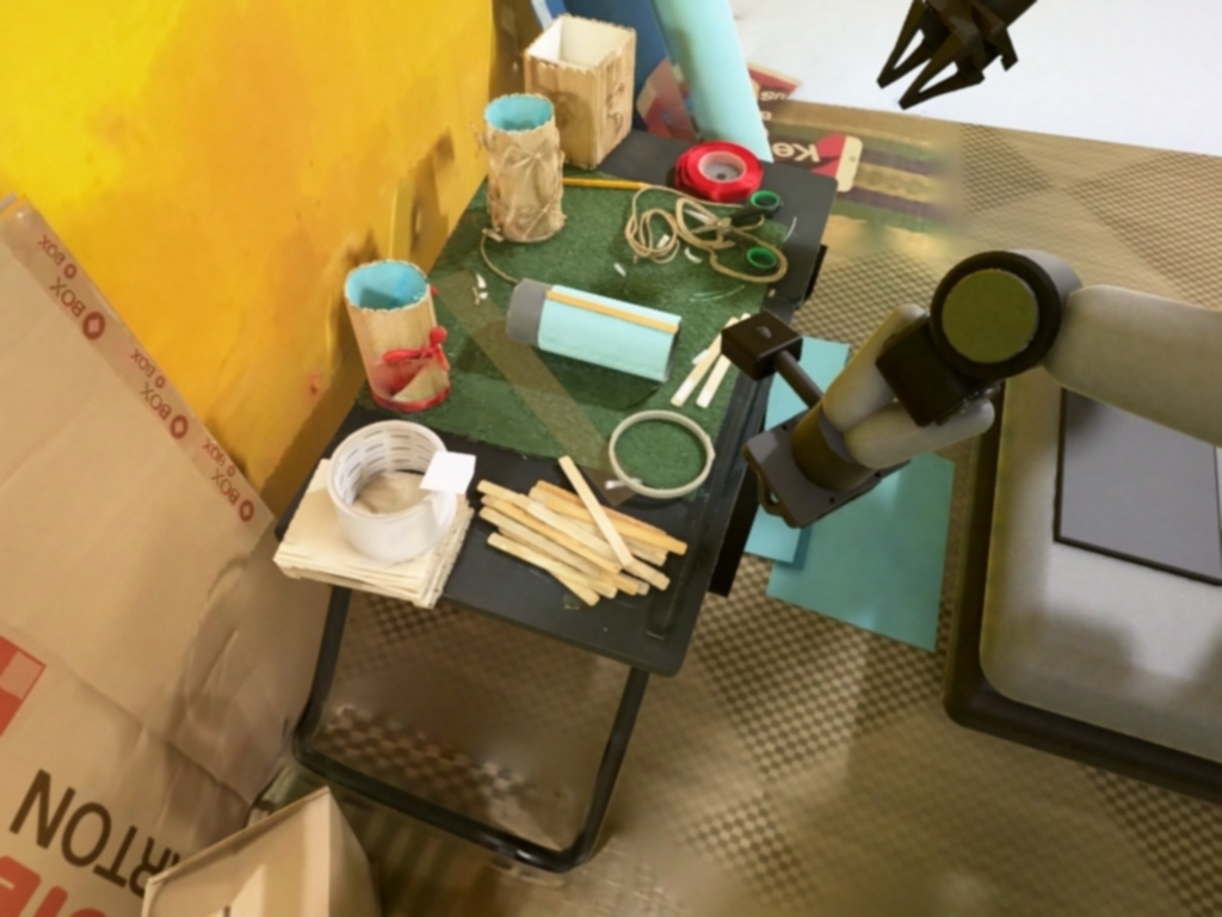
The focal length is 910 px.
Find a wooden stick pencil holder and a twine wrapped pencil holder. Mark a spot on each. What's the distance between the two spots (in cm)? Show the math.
Wooden stick pencil holder: pixel (401, 315), depth: about 77.5 cm
Twine wrapped pencil holder: pixel (518, 173), depth: about 94.1 cm
Gap in the image plane: about 19.2 cm
Depth gap = 94.1 - 77.5 = 16.6 cm
Distance = sqrt(gap in the image plane^2 + depth gap^2) = sqrt(19.2^2 + 16.6^2) = 25.4 cm
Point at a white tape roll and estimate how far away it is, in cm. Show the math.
Position in the image: (419, 522)
Edge pixels: (361, 551), (423, 427)
Apparent size = sqrt((423 - 361)^2 + (551 - 427)^2) = 139 px
True size: about 11.3 cm
Depth = focal length * true size / apparent size = 910 * 11.3 / 139 = 74.0 cm
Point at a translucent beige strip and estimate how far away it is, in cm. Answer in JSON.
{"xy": [594, 463], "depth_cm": 84.2}
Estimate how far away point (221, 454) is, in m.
0.764
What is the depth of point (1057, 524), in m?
0.848
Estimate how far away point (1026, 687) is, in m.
0.796
